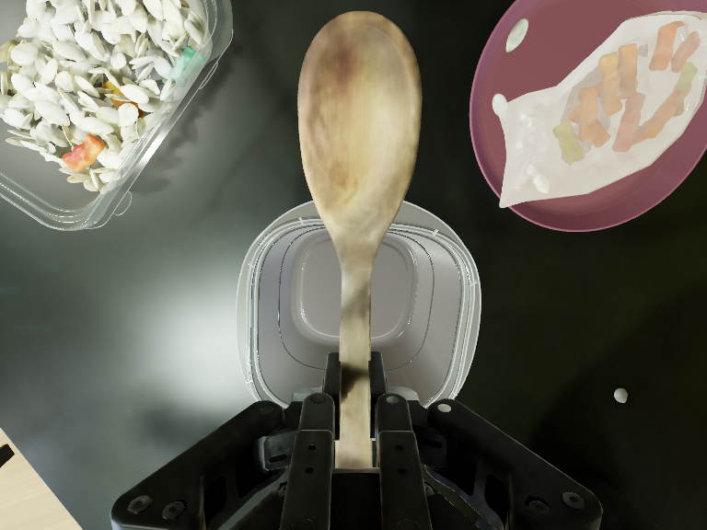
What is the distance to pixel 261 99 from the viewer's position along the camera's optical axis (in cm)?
30.1

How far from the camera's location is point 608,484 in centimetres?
40.8

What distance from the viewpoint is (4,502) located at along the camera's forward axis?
124.6 centimetres

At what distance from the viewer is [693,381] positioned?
383 millimetres

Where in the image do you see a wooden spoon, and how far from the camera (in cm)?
[371,76], 15.1 cm

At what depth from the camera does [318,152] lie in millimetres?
157

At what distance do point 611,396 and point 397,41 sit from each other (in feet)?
1.29

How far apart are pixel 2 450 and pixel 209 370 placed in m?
0.37

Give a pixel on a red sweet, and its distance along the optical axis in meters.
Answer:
(89, 155), 0.275 meters

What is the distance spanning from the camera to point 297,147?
31.1 cm

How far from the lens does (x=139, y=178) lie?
1.029 feet

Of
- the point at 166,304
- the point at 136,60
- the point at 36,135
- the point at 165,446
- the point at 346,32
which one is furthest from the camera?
the point at 165,446

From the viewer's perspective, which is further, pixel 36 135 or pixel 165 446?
pixel 165 446

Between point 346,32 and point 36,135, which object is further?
point 36,135

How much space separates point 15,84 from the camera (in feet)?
0.87

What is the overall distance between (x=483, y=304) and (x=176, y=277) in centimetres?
26.5

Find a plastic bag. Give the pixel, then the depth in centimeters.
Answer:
(613, 102), 27.7 centimeters

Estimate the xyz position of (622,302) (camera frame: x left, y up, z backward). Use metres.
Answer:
(-0.240, -0.033, -0.357)

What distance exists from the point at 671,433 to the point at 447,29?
0.43 metres

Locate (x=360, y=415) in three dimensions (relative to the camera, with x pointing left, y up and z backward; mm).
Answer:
(-3, -72, -191)
